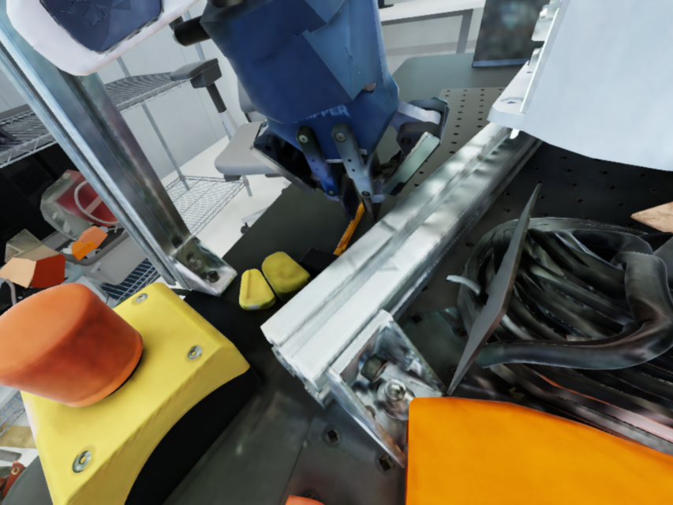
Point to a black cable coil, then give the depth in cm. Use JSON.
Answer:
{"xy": [607, 342], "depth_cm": 9.6}

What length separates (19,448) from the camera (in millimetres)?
781

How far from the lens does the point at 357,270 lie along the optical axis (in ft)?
0.49

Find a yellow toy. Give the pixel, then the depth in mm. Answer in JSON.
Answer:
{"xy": [258, 297], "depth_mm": 194}

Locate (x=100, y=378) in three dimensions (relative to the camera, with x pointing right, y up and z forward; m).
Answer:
(-0.091, -0.048, 0.095)

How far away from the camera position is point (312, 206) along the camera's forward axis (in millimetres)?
289

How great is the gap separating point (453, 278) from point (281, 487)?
13.6cm

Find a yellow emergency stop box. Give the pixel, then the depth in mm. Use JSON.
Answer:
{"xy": [88, 408], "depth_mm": 102}

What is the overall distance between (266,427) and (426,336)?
0.10m

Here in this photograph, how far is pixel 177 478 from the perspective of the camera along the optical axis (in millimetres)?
124

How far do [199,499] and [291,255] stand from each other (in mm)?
165

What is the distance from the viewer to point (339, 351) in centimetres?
11.8

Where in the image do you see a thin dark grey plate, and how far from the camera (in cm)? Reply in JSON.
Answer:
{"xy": [496, 311], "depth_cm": 9.6}

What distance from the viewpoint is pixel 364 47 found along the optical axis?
117 millimetres

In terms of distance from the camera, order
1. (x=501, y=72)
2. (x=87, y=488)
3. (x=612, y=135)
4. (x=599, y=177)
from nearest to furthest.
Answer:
(x=87, y=488) → (x=612, y=135) → (x=599, y=177) → (x=501, y=72)

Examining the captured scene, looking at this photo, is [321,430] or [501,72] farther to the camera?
[501,72]

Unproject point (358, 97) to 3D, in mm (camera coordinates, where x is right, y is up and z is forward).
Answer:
(10, 79, 139)

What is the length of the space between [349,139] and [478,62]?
618 mm

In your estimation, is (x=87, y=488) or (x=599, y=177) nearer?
(x=87, y=488)

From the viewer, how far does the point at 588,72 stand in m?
0.16

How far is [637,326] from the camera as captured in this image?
9.9cm
